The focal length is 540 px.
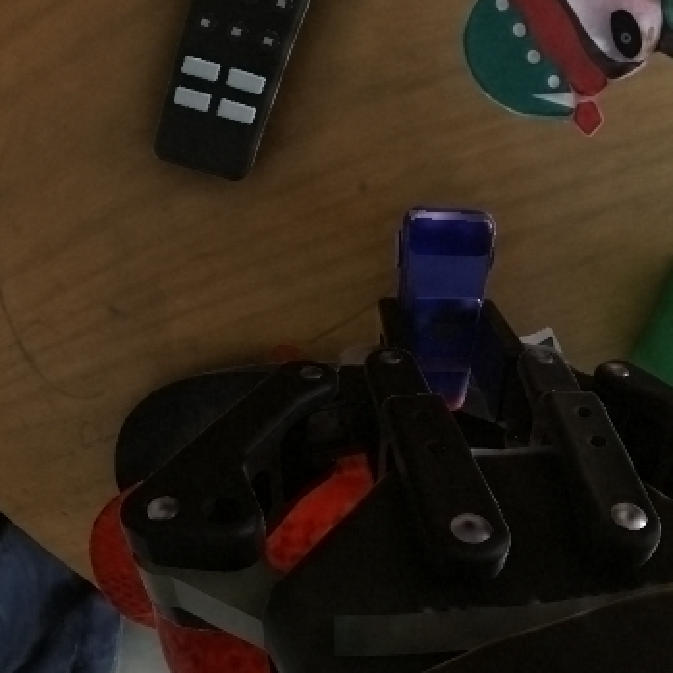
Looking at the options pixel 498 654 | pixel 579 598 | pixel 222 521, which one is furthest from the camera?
pixel 222 521

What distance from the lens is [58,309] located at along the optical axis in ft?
0.697

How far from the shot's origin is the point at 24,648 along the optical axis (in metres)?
0.368

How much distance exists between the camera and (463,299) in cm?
14.6

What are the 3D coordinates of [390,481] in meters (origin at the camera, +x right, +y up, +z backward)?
(0.009, -0.025, -0.090)

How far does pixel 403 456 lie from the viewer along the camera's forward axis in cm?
8.6

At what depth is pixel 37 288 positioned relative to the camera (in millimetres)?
206

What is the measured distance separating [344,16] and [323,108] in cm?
3.2

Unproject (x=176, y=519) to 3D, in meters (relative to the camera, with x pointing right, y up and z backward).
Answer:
(-0.025, -0.028, -0.078)

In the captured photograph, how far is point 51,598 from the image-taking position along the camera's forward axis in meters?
0.428

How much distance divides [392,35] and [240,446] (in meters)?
0.132

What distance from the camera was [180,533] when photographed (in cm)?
7.6

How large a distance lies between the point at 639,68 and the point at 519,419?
13.0 cm

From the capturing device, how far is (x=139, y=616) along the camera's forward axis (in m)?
0.254

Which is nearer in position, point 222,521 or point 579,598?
point 579,598

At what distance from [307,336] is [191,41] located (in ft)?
0.405

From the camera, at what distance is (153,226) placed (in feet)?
0.628

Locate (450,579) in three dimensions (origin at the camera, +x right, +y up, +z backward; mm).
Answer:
(16, -33, -68)

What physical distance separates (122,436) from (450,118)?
0.209 metres

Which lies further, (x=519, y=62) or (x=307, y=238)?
(x=307, y=238)

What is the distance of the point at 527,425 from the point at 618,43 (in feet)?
0.431

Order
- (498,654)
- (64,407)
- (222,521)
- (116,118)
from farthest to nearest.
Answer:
(64,407)
(116,118)
(222,521)
(498,654)
